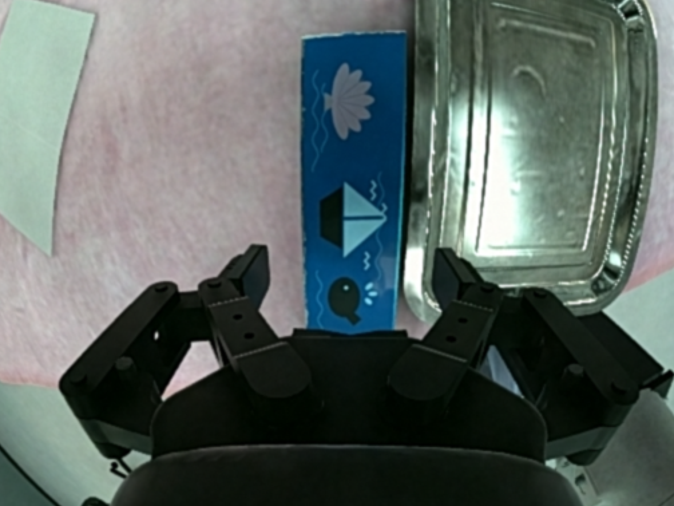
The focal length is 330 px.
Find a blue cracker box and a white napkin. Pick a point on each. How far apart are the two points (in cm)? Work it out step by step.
Blue cracker box: at (336, 275), depth ≈ 16.1 cm
White napkin: at (20, 76), depth ≈ 17.3 cm
Offset in the image plane ≈ 32.1 cm
Depth offset = 17.3 − 16.1 = 1.2 cm
Total distance = √(offset in the image plane² + depth offset²) = √(32.1² + 1.2²) = 32.1 cm
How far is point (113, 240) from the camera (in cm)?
21.1
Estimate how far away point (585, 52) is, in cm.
17.2
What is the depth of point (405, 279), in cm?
19.6
